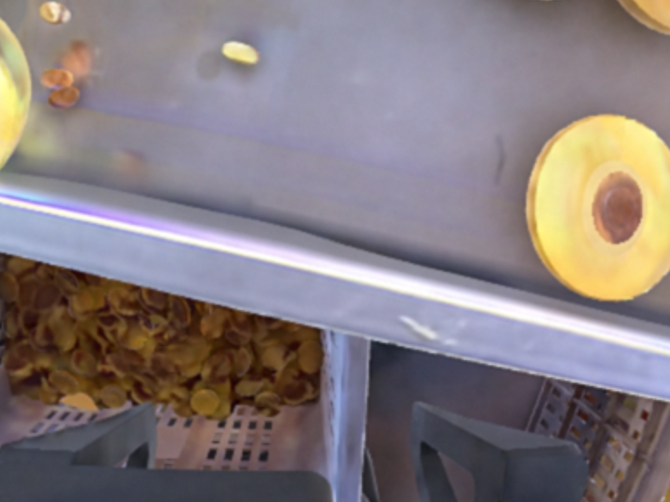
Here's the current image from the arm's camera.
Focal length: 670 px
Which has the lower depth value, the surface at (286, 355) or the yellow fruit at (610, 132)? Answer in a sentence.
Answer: The yellow fruit at (610, 132) is closer.
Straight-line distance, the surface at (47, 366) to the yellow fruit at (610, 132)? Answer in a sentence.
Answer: It comes to 56.9 centimetres.
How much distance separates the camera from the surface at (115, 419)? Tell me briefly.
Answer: Roughly 16.3 centimetres.
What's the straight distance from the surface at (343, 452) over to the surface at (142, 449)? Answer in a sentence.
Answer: It comes to 23.5 centimetres.
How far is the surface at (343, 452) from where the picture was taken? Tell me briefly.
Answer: 40.2 centimetres from the camera.
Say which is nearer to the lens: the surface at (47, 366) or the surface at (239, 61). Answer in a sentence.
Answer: I'd say the surface at (239, 61).
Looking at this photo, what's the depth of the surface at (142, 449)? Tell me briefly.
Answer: Somewhere near 18.6 centimetres.
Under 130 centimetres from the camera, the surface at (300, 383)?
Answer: yes
